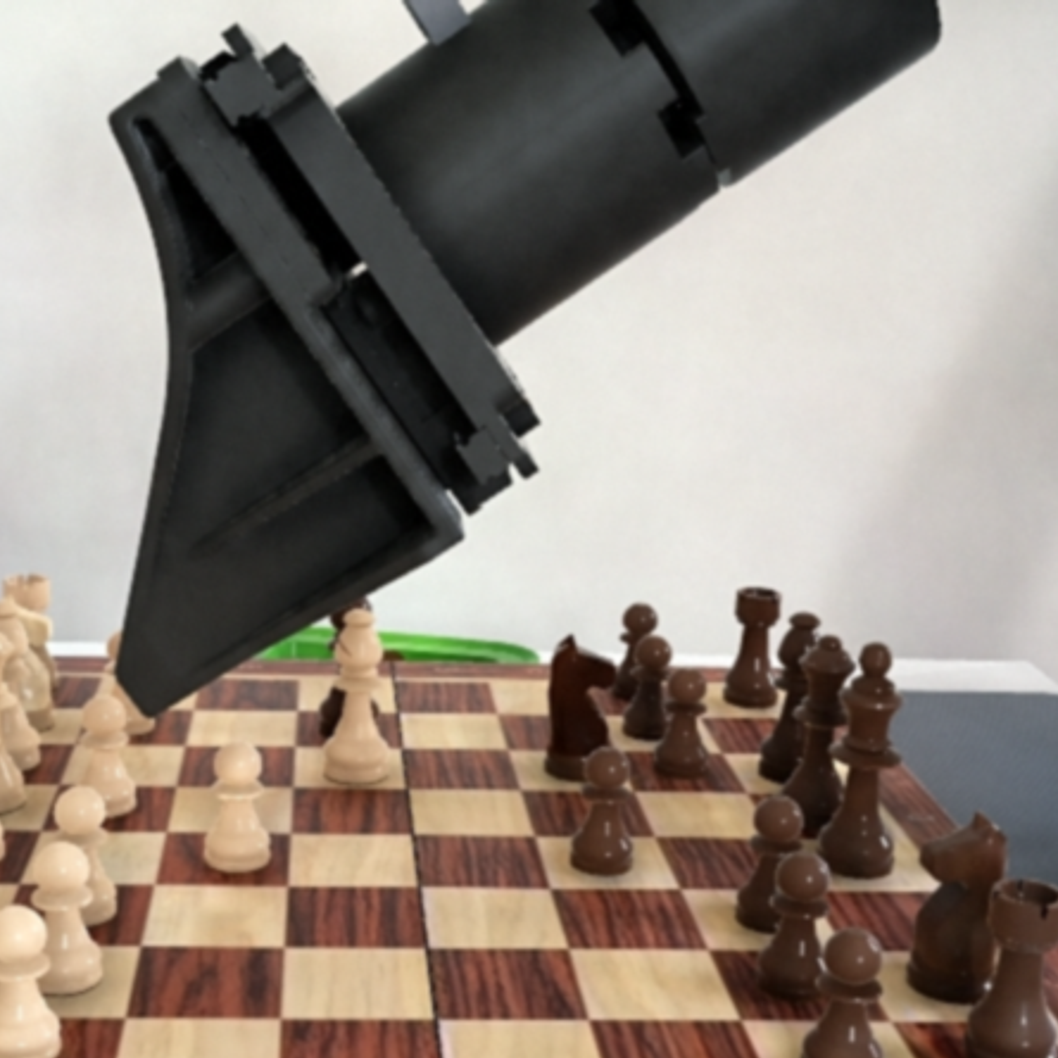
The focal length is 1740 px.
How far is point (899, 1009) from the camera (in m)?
0.351
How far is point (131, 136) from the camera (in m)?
0.308
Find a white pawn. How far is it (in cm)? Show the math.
Location: (234, 785)
Edge pixels: (237, 740), (237, 874)
Size in the image = 874 - 740 = 134 px
True size ~ 3.1 cm
Distance from the camera = focal length * true size / size in the image = 1740 * 3.1 / 134 = 40.3 cm
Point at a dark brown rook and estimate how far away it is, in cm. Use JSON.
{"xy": [1018, 1040], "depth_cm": 32.3}
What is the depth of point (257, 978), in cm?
35.4
